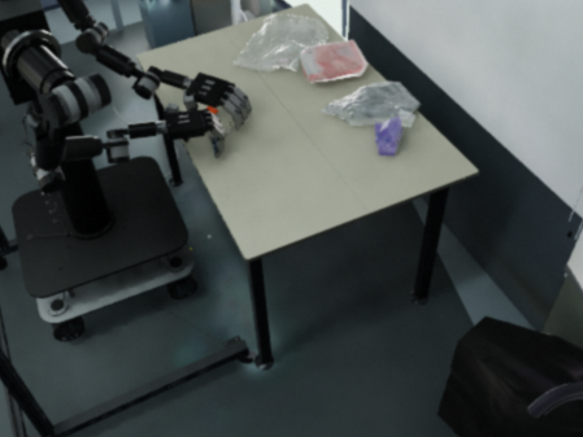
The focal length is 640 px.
How far apart, point to point, are the clear plastic bag at [278, 47] and the red package at [339, 61]? (in meters) No need to be exact.
Approximately 0.3 m
Along the viewing direction, how far away is the clear plastic bag at [278, 47]? (in meters) No need to be exact.
Approximately 2.5 m
What's the depth of the red package at [339, 61] in this frame? (in meters) No need to be exact.
Approximately 2.4 m
Tell me the distance from the camera to the purple package at [386, 132]. (in meters) No need to be exact.
Approximately 2.1 m
From the camera's point of view, which is nearer: the surface at [370, 335] or the surface at [364, 145]?
The surface at [364, 145]
The surface at [130, 222] or the surface at [481, 352], farther from camera?
The surface at [130, 222]
Please tell me whether the surface at [60, 218] or the surface at [238, 215] is farther from the camera.
The surface at [60, 218]
what is distance of the surface at [157, 392] to the camera
(in meters) No need to be exact.
Approximately 2.3 m
